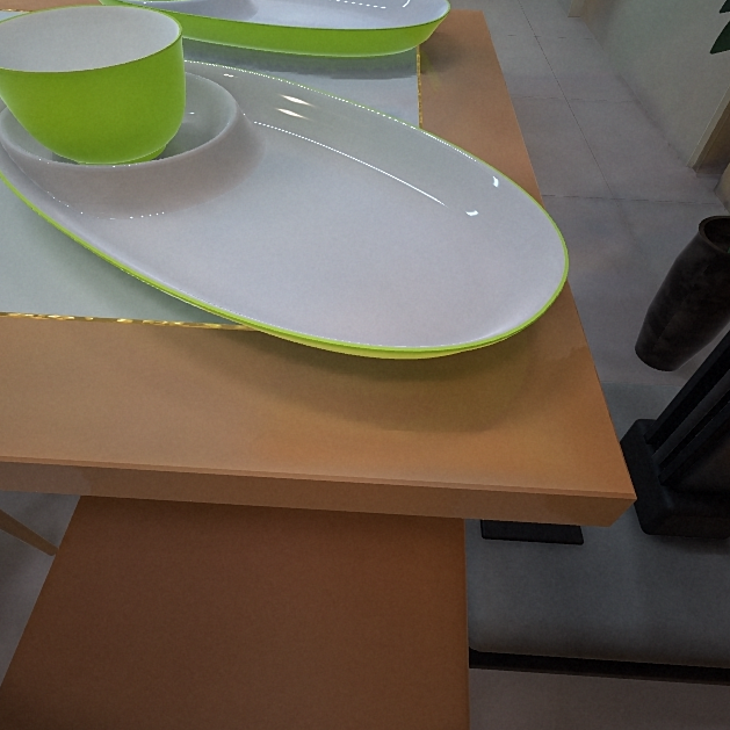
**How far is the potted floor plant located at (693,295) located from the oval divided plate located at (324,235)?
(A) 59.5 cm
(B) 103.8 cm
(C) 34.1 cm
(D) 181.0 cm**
B

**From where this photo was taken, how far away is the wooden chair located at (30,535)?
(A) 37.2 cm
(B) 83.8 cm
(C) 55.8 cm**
B

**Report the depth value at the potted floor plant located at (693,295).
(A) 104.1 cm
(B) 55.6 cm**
A

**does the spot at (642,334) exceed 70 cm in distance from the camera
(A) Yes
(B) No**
A

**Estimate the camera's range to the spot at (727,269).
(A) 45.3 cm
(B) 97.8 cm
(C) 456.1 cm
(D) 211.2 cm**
B

